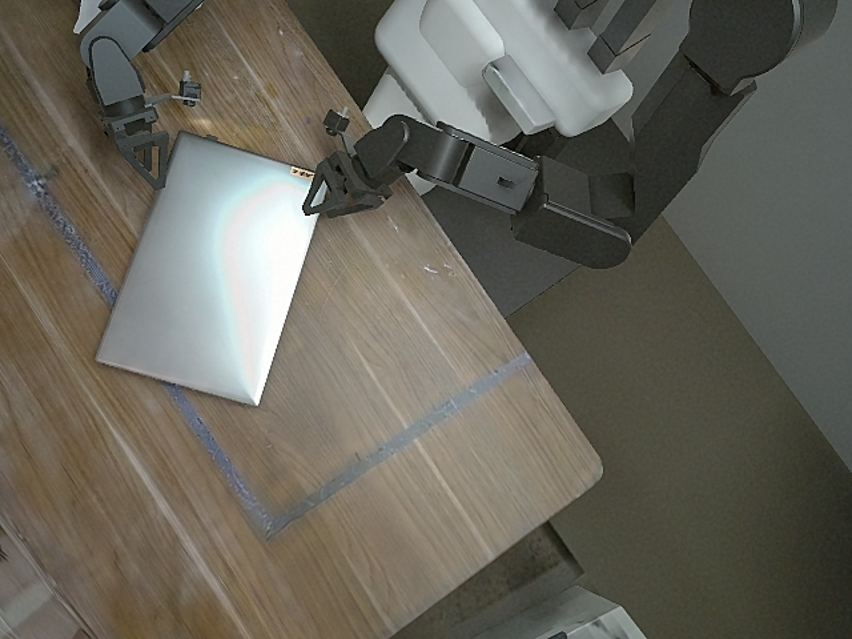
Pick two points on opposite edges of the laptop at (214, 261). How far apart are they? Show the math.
True size ≈ 36.5 cm
Edges: (175, 384), (250, 150)
Size in pixels = √((250 − 175)² + (384 − 150)²) = 246 px
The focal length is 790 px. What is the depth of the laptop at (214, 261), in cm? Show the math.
Distance from the camera = focal length × true size / size in pixels = 790 × 36.5 / 246 = 117.2 cm
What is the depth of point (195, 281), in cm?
114.8
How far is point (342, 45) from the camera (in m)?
2.203
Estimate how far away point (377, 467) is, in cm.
115.7
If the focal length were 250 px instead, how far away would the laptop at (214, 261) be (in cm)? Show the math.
Distance from the camera = focal length × true size / size in pixels = 250 × 36.5 / 246 = 37.1 cm
